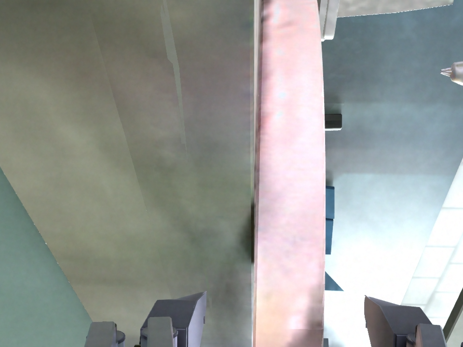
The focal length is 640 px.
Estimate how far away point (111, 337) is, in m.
0.14
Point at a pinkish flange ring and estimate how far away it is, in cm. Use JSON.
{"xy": [284, 76], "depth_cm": 21.7}
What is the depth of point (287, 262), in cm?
19.7
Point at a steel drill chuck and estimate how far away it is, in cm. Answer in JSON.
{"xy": [460, 73], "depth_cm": 113.6}
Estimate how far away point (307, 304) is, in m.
0.20
